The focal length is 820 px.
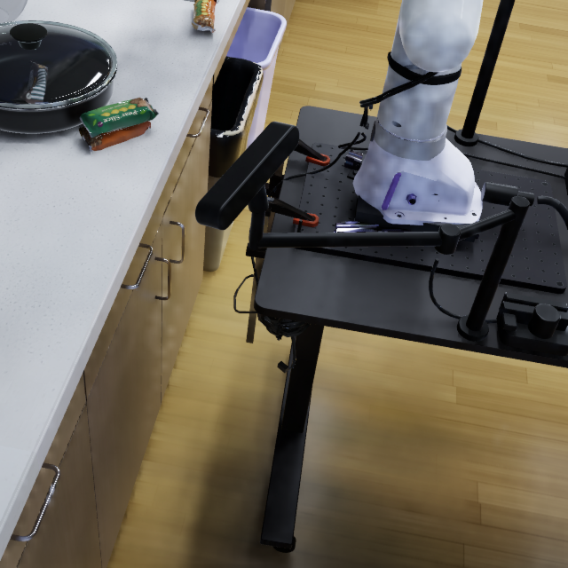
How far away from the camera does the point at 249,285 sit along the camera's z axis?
237.4 centimetres

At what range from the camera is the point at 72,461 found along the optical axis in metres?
1.186

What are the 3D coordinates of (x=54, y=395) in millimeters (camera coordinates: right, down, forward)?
(-268, 130, 964)

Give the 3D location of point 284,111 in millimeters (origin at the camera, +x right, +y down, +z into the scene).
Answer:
(2, -641, 3064)

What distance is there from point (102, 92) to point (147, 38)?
0.973 feet

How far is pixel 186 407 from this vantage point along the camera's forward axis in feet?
6.683

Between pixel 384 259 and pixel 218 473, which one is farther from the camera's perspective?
pixel 218 473

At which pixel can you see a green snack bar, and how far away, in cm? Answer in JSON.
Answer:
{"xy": [109, 122], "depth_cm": 130.1}

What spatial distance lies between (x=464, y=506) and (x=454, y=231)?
3.536 feet

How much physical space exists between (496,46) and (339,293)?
575 millimetres

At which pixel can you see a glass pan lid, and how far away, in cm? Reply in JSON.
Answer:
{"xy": [38, 54], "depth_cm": 133.6}

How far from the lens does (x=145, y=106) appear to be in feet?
4.389

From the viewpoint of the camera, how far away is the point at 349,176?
150.1 centimetres

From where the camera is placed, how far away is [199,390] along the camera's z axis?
207.9 centimetres

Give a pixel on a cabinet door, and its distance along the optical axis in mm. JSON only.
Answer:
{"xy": [128, 370], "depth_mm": 1463}

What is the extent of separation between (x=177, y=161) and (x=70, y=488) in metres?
0.651

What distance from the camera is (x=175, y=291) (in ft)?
5.937

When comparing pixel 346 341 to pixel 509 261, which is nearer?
pixel 509 261

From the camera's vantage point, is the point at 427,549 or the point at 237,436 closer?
the point at 427,549

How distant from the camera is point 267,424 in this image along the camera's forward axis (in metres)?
2.026
